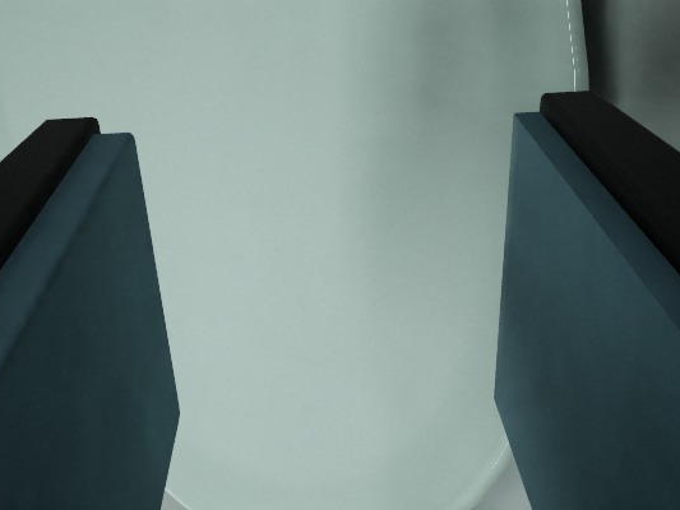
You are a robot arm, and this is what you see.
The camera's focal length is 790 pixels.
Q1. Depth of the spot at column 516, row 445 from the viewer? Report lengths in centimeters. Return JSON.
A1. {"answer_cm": 6.8}

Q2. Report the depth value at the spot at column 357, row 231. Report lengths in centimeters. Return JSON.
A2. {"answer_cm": 16.0}

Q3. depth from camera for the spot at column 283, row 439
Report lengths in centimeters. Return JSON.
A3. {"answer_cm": 20.1}

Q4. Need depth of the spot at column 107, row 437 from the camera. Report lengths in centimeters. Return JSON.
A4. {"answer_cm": 5.0}

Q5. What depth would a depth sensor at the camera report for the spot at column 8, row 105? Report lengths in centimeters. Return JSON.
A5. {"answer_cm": 26.8}

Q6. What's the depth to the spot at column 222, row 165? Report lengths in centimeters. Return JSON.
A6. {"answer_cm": 18.7}

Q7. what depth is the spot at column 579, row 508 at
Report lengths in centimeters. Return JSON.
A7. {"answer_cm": 5.1}

